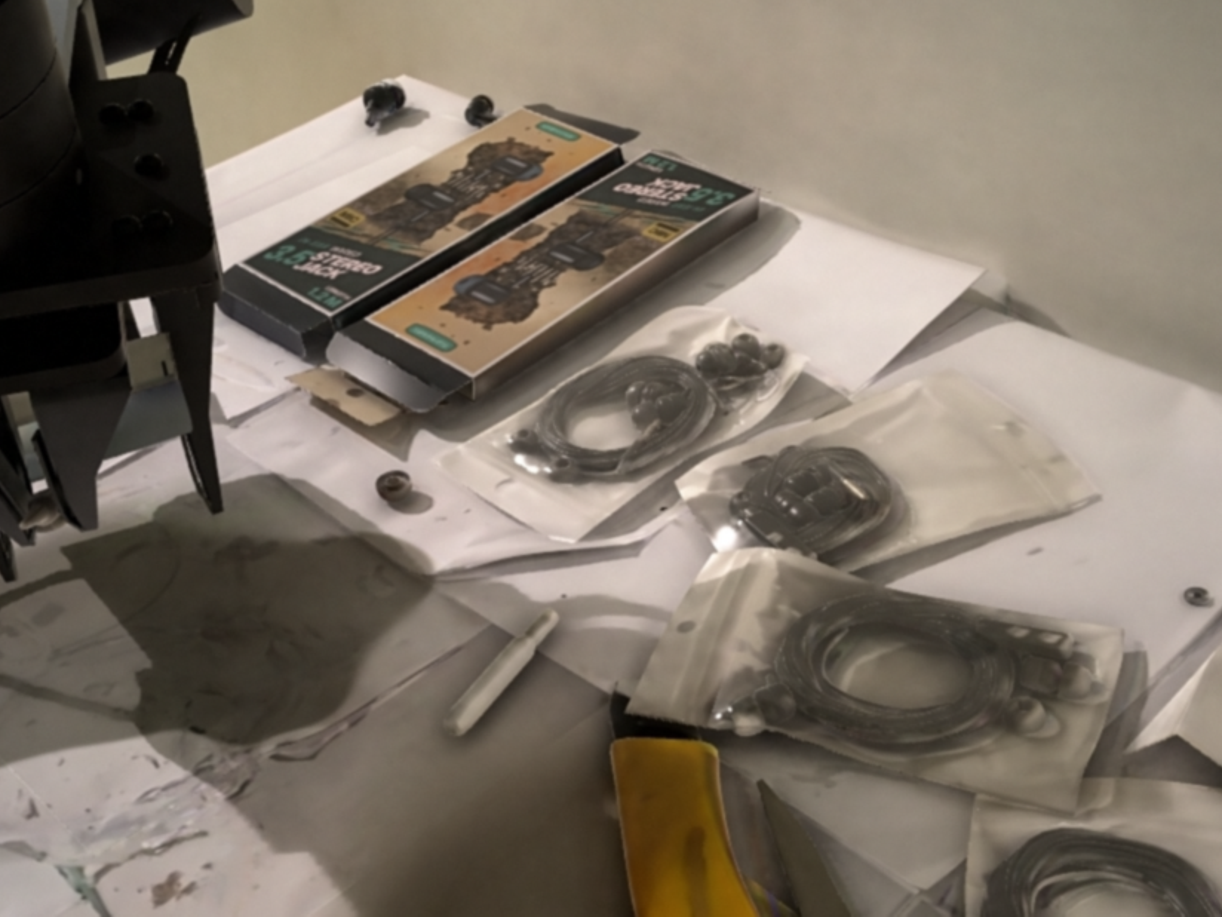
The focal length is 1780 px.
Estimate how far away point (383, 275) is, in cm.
78.1
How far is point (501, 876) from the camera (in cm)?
52.3
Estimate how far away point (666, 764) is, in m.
0.53
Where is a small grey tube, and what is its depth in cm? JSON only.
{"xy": [464, 707], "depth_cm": 56.8}
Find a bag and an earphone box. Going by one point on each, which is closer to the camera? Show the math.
Bag: pixel (917, 705), depth ~ 54.9 cm
Earphone box: pixel (565, 288), depth ~ 75.7 cm
Compare the depths: 54.9 < 75.7
Closer to the camera: bag
